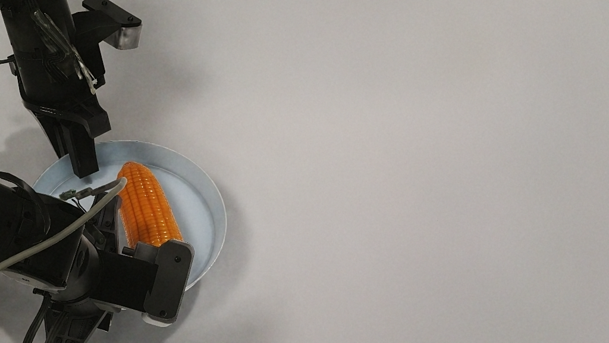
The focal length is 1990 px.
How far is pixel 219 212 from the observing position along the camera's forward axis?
1.764 m

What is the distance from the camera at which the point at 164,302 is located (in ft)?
5.152

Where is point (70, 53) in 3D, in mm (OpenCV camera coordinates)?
(-199, -100, 1688)

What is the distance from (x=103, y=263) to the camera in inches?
61.83

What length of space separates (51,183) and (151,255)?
222 millimetres

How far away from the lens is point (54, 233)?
1.461 m

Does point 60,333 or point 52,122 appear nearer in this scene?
point 60,333

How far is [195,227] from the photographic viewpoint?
5.796 feet

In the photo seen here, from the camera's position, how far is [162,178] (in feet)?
5.895

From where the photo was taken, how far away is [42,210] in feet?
4.625

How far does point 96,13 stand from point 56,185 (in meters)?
0.160

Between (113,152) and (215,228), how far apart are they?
4.75 inches

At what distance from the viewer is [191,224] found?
5.800 feet

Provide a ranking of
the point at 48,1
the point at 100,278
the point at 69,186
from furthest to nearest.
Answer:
the point at 69,186
the point at 48,1
the point at 100,278

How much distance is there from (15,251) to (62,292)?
0.094m

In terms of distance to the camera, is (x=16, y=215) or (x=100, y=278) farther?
(x=100, y=278)

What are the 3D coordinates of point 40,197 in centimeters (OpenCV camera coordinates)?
(-19.4, 1.9, 146.2)

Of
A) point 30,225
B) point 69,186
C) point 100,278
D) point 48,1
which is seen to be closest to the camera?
point 30,225

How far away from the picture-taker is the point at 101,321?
5.344ft

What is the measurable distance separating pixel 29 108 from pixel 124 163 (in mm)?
116

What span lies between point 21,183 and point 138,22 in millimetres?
366

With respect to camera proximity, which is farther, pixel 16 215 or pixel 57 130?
pixel 57 130

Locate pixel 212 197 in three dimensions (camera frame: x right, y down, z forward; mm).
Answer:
(-83, 23, 1775)
